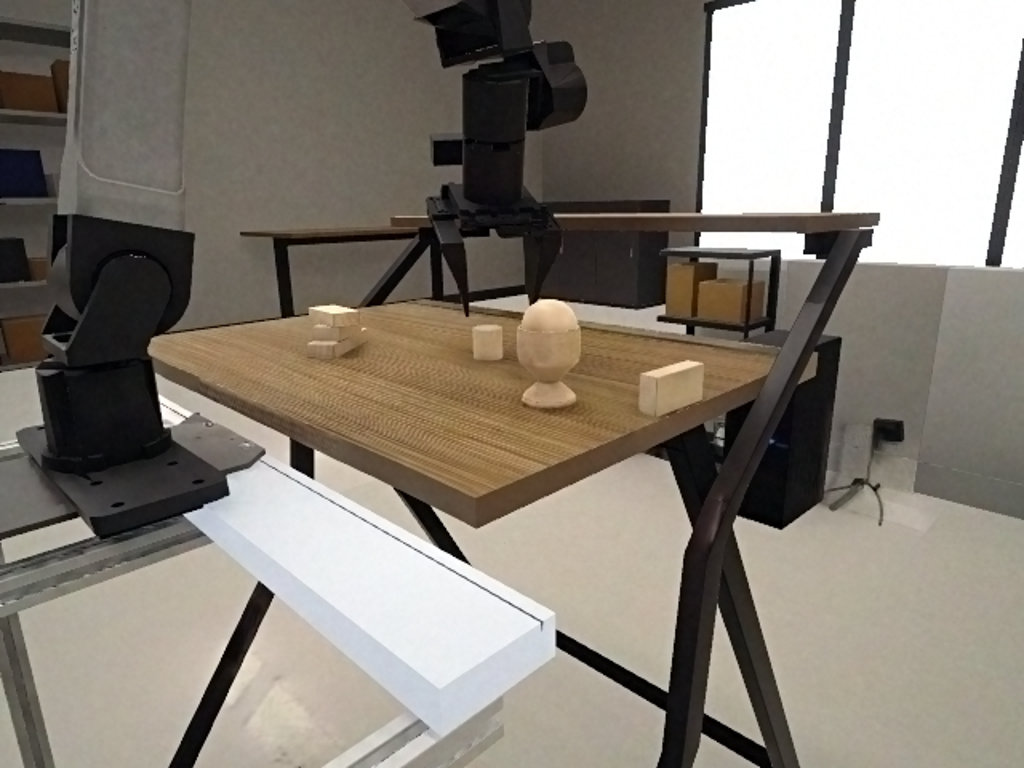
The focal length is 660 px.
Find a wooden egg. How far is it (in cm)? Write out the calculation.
Pixel: (552, 316)
Edges: (523, 316), (574, 316)
Apparent size = 574 - 523 = 51 px
True size ≈ 3.7 cm
Distance from the camera = focal length · true size / apparent size = 660 · 3.7 / 51 = 47.9 cm
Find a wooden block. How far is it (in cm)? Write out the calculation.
Pixel: (687, 389)
Edges: (664, 366), (677, 409)
Apparent size = √((677 - 664)² + (409 - 366)²) = 45 px
True size ≈ 3.3 cm
Distance from the camera = focal length · true size / apparent size = 660 · 3.3 / 45 = 48.4 cm
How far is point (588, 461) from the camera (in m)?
0.406
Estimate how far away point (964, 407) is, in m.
1.882
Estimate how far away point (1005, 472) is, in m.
1.842
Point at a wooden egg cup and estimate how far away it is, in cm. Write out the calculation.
Pixel: (560, 348)
Edges: (548, 332), (548, 408)
Apparent size = 408 - 332 = 76 px
True size ≈ 5.7 cm
Distance from the camera = focal length · true size / apparent size = 660 · 5.7 / 76 = 49.5 cm
